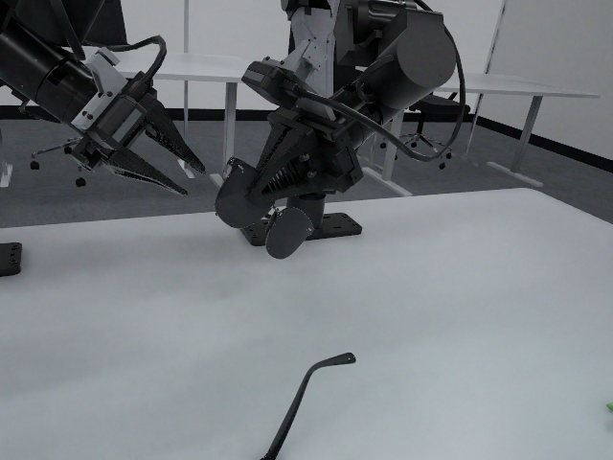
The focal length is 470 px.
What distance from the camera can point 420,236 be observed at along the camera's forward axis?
816 millimetres

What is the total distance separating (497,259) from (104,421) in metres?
0.62

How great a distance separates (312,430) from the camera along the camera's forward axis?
1.363ft

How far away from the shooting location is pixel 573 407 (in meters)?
0.48

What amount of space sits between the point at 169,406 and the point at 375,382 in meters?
0.20

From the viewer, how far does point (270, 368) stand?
0.48 metres

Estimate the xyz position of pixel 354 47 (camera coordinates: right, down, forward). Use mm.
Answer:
(48, -183, 469)

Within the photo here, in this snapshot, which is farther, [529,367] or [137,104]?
[529,367]

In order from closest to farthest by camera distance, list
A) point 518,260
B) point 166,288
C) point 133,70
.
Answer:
point 166,288 → point 518,260 → point 133,70

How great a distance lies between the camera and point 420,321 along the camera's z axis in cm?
58.5

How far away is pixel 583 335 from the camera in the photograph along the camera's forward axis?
59.8 cm

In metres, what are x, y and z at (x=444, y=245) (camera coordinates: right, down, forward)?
(0.234, 0.027, 0.792)

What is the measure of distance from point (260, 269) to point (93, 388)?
0.27m

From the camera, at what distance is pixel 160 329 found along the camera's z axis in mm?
515

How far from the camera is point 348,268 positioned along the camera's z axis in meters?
0.68

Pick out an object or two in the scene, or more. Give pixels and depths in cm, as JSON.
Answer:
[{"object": "black sunglasses", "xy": [286, 236], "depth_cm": 50.2}]

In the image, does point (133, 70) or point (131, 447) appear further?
point (133, 70)

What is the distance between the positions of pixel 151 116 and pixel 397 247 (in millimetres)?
460
